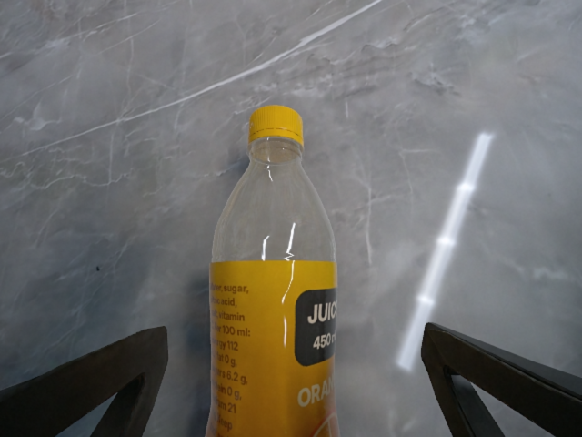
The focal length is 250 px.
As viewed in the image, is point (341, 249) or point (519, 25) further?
point (519, 25)

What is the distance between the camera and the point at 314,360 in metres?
0.092

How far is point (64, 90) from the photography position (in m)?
0.189

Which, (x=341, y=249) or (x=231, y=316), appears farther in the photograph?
(x=341, y=249)

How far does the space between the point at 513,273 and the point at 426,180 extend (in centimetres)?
7.2

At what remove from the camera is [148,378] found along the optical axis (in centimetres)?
7.4

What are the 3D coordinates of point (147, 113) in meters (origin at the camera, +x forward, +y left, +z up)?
(0.181, 0.105, 0.077)

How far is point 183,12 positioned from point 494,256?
0.937 ft

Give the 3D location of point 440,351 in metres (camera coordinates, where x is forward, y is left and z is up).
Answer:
(0.074, -0.045, -0.040)

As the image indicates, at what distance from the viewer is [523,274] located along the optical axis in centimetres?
14.3

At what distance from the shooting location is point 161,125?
178 mm

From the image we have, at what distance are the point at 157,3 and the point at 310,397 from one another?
0.954 feet

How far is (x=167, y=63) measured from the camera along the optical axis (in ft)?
0.620

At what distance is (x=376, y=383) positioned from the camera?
13.6 cm

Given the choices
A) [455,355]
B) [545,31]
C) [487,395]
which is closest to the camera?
[455,355]

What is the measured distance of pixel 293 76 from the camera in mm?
180

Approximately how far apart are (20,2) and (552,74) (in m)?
0.423
